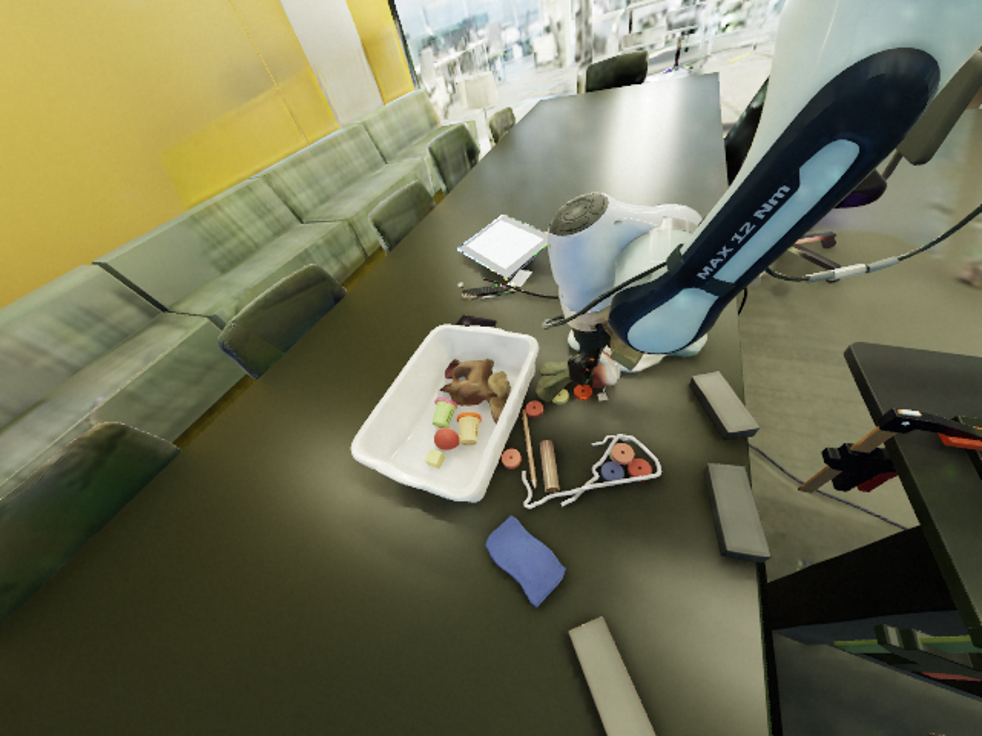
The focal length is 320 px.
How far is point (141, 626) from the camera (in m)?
0.556
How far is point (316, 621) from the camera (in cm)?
50.3
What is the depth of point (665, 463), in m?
0.547
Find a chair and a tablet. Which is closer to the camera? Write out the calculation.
Chair: pixel (36, 517), depth ≈ 64.8 cm
Tablet: pixel (522, 239), depth ≈ 101.8 cm
Compare the depths: 64.8 < 101.8
Answer: chair
